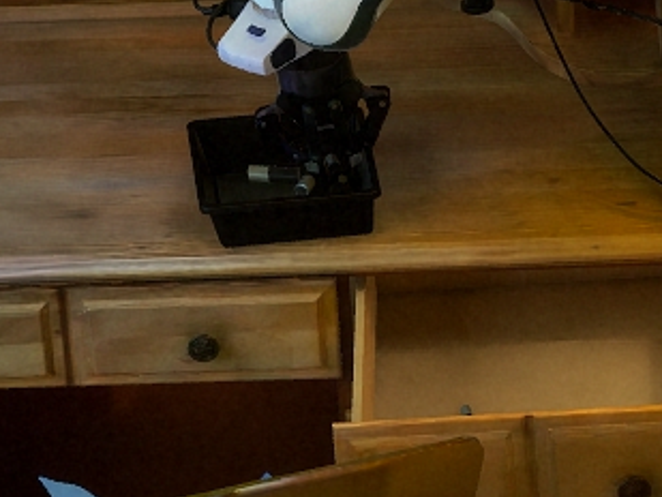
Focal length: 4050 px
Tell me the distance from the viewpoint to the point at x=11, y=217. roughly 396 centimetres
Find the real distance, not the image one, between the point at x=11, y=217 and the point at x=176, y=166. roughly 18 centimetres
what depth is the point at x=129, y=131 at roughly 408 centimetres
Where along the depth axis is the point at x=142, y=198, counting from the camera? roughly 397 centimetres
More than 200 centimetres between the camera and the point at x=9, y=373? yes
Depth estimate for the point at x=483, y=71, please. roughly 414 centimetres
